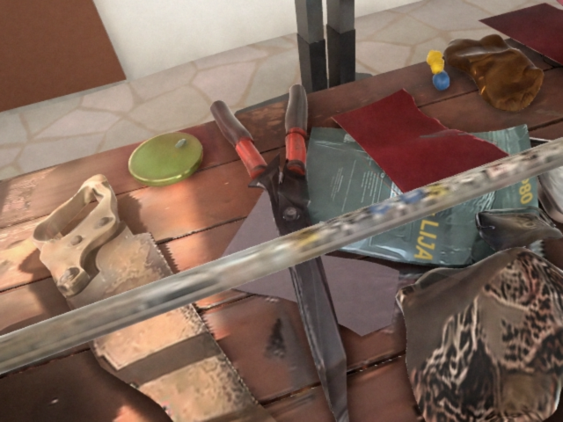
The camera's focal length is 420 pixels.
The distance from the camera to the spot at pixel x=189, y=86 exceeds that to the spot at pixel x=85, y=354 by 1822 millimetres.
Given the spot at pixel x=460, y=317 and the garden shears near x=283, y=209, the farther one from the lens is the garden shears near x=283, y=209.
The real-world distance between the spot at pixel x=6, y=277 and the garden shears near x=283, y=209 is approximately 341 millimetres.
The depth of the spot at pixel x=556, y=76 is 637 millimetres.
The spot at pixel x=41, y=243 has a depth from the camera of 490 millimetres.
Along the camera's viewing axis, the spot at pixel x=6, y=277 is 502 millimetres out.
